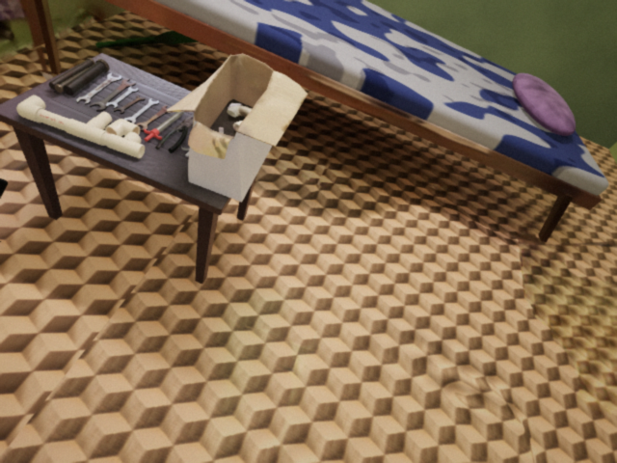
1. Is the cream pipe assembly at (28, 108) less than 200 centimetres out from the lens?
Yes
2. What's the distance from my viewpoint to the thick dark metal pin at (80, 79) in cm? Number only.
106.6
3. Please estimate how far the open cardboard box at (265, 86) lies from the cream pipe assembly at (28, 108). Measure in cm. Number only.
60.1
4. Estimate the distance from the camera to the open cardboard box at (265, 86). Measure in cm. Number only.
105.7
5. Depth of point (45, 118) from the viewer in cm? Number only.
93.4
